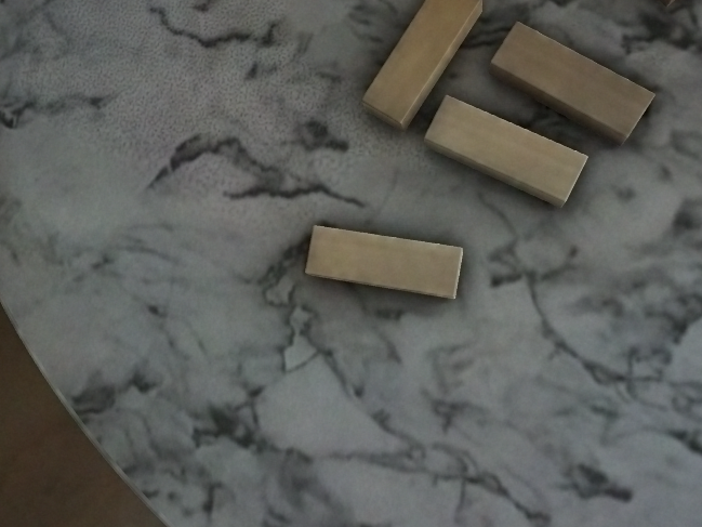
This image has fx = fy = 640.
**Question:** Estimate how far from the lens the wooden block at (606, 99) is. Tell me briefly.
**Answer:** Around 12.1in.

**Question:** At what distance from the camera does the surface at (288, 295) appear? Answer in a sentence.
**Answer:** I'd estimate 13.4in.

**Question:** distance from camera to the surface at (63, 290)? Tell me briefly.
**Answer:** Around 14.4in.

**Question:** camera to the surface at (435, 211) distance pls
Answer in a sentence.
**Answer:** It's roughly 13.1in from the lens.

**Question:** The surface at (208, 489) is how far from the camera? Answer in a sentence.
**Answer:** I'd say 13.3in.

